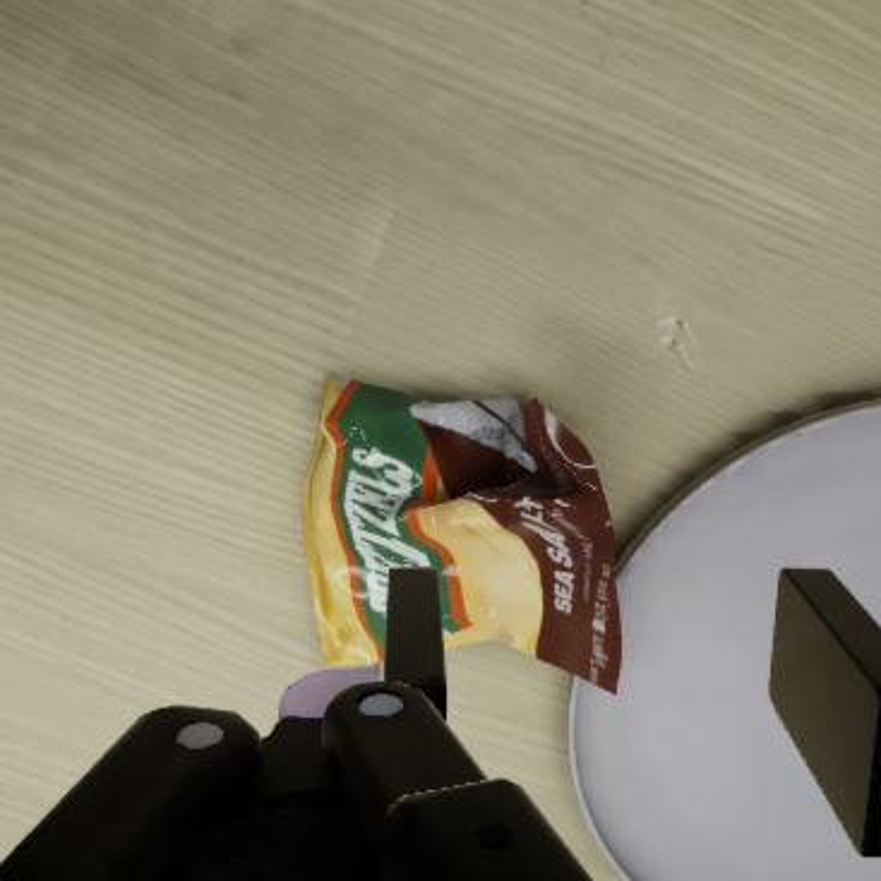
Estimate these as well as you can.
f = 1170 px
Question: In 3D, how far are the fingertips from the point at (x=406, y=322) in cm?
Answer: 26.9 centimetres

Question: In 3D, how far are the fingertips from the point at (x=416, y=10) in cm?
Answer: 28.2 centimetres

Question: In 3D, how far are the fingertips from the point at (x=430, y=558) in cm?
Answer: 26.9 centimetres

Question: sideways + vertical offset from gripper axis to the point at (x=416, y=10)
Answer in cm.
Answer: 2.4 centimetres to the left, 10.3 centimetres up

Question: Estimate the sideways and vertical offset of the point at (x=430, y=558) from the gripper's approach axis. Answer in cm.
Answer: 1.8 centimetres to the left, 9.2 centimetres down

